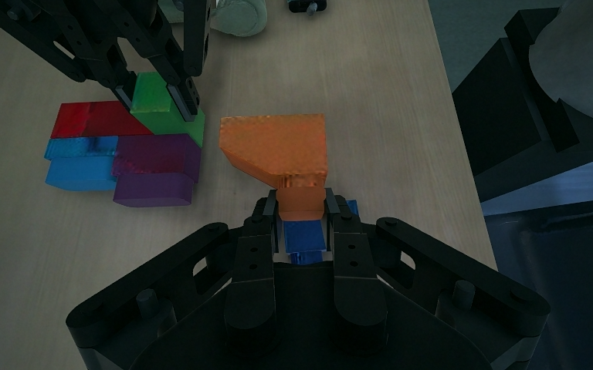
The distance from the gripper fingertips to the blue toy block at x=74, y=159 is what? Answer in cm. Digits only.
Answer:
20.8
The green toy block at x=154, y=92 — how much sideways and how much up or down to line up? Answer in cm.
Answer:
left: 11.2 / up: 6.4
how far till the fingertips are even with the purple toy block at x=141, y=179
Answer in cm. Digits only.
Answer:
5.9
If the end effector travels 16 cm straight along where it's pointed, does it stop short of the green toy block at x=154, y=92? Yes or no?
Answer:
No.
